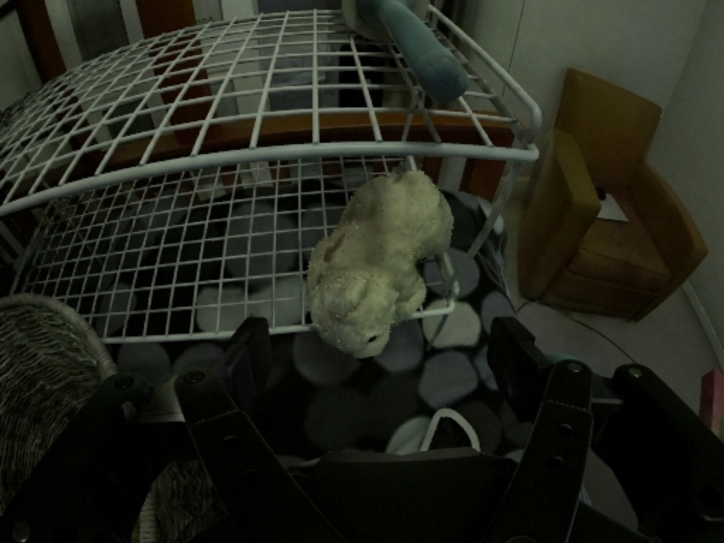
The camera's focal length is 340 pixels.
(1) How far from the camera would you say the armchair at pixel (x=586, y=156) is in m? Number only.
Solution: 1.31
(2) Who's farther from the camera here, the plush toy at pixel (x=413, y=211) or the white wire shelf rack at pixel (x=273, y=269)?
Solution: white wire shelf rack
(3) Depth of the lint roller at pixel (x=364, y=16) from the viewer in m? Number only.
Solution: 0.19
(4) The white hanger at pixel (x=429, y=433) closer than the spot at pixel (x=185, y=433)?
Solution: no
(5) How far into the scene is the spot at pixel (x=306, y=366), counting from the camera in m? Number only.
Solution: 0.40
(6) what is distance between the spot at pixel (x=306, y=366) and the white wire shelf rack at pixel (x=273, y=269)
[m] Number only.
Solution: 0.15
